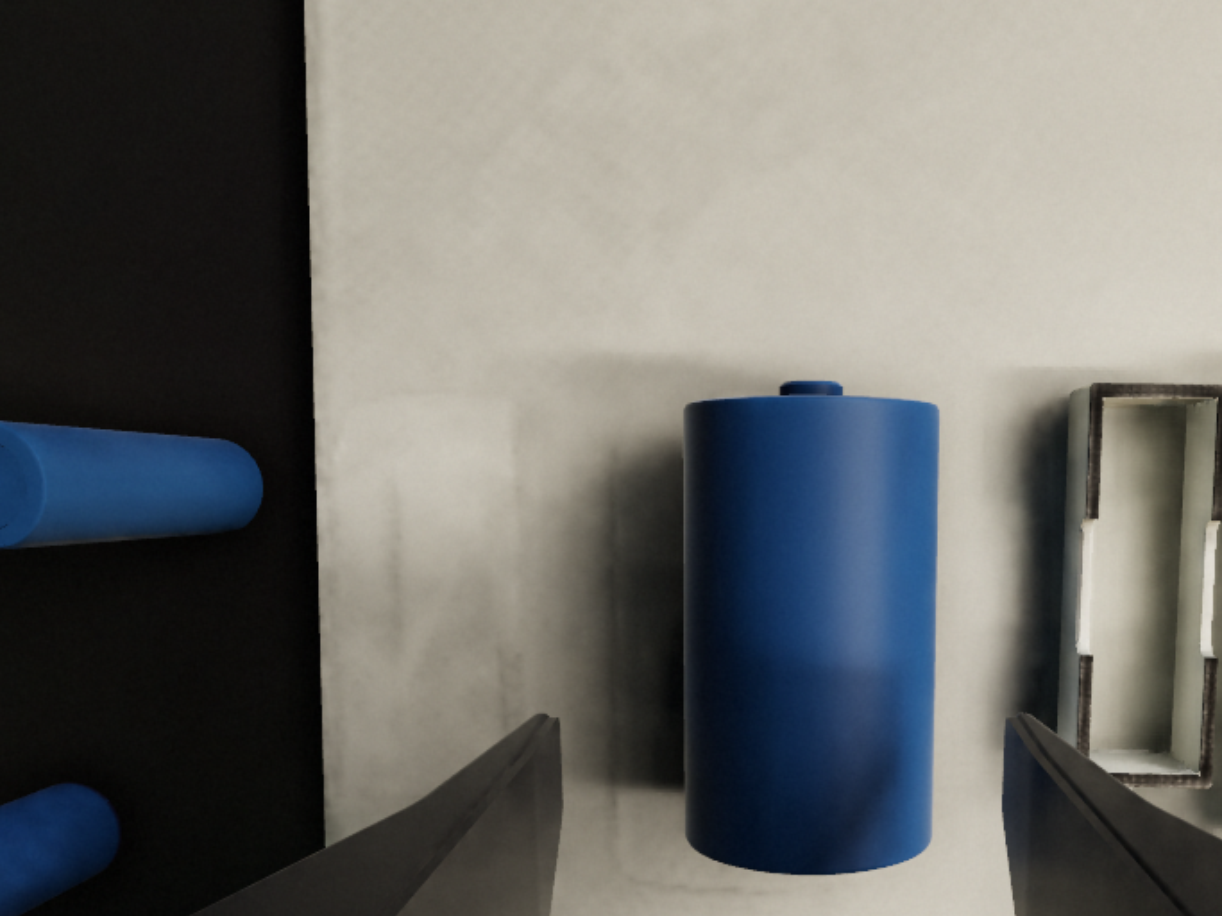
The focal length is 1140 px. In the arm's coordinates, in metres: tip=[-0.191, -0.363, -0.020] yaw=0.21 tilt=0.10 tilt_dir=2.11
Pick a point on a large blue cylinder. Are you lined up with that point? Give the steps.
Large blue cylinder: at (772, 786)
Spot straight below the gripper: (784, 747)
Offset right in the image ≈ -0.001 m
Offset up in the image ≈ -0.005 m
Image right, in the arm's axes = (cos(yaw), sin(yaw)) = (cos(0.21), sin(0.21)) = (0.978, 0.208)
Image up, in the arm's axes = (-sin(yaw), cos(yaw)) = (-0.208, 0.978)
Move = offset right × image right + offset up × image up = -0.001 × (0.978, 0.208) + (-0.005) × (-0.208, 0.978) = (0.000, -0.005) m
New position = tip + move = (-0.191, -0.363) + (0.000, -0.005) = (-0.191, -0.368) m
Length of the move = √(0.000² + (-0.005)²) = 0.005 m
Lined up (within 0.02 m)? 0.005 < 0.02, so yes
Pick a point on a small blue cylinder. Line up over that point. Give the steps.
Small blue cylinder: at (27, 843)
Spot straight below the gripper: (784, 747)
Offset right in the image ≈ -0.108 m
Offset up in the image ≈ -0.019 m
Image right, in the arm's axes = (cos(yaw), sin(yaw)) = (cos(0.21), sin(0.21)) = (0.978, 0.208)
Image up, in the arm's axes = (-sin(yaw), cos(yaw)) = (-0.208, 0.978)
Move = offset right × image right + offset up × image up = -0.108 × (0.978, 0.208) + (-0.019) × (-0.208, 0.978) = (-0.102, -0.041) m
New position = tip + move = (-0.191, -0.363) + (-0.102, -0.041) = (-0.293, -0.404) m
Length of the move = √((-0.102)² + (-0.041)²) = 0.110 m
Already lined up (within 0.02 m)? 0.110 ≥ 0.02, so no
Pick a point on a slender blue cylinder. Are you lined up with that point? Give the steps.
Slender blue cylinder: at (113, 476)
Spot straight below the gripper: (784, 747)
Offset right in the image ≈ -0.081 m
Offset up in the image ≈ 0.033 m
Image right, in the arm's axes = (cos(yaw), sin(yaw)) = (cos(0.21), sin(0.21)) = (0.978, 0.208)
Image up, in the arm's axes = (-sin(yaw), cos(yaw)) = (-0.208, 0.978)
Move = offset right × image right + offset up × image up = -0.081 × (0.978, 0.208) + 0.033 × (-0.208, 0.978) = (-0.086, 0.015) m
New position = tip + move = (-0.191, -0.363) + (-0.086, 0.015) = (-0.277, -0.348) m
Length of the move = √((-0.086)² + 0.015²) = 0.087 m
Lined up (within 0.02 m)? 0.087 ≥ 0.02, so no
